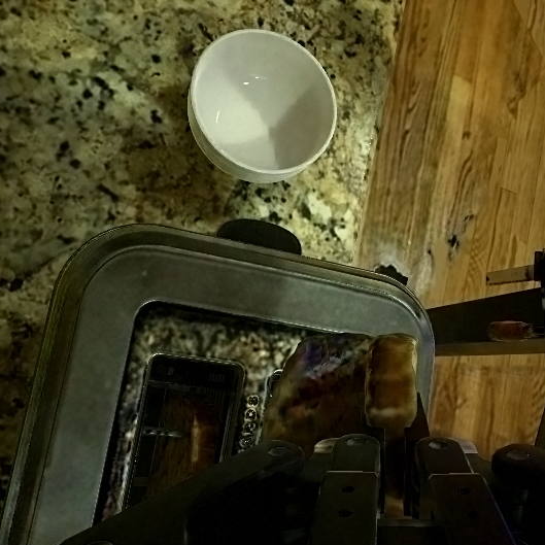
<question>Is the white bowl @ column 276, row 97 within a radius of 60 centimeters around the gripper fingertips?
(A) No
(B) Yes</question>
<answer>B</answer>
